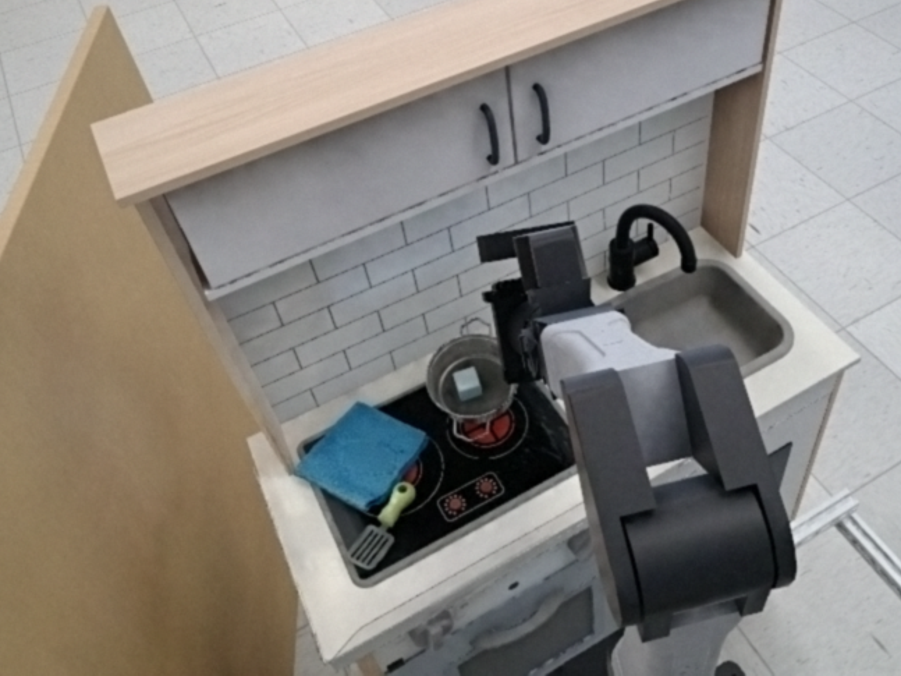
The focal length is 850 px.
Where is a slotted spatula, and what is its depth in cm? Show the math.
Position in the image: (403, 501)
Endpoints: (357, 565), (413, 487)
Apparent size = sqrt((413 - 357)**2 + (565 - 487)**2) = 96 px
Real size ~ 9.2 cm
Depth = focal length * real size / apparent size = 850 * 9.2 / 96 = 81.5 cm
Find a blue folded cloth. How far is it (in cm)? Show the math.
Position in the image: (365, 432)
Endpoints: (332, 494), (391, 416)
Apparent size = sqrt((391 - 332)**2 + (494 - 416)**2) = 98 px
Real size ~ 10.7 cm
Depth = focal length * real size / apparent size = 850 * 10.7 / 98 = 92.8 cm
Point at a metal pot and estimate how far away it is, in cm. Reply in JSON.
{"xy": [475, 353], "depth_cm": 94.1}
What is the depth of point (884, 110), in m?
2.389
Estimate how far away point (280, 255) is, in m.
0.731
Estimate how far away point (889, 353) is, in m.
1.817
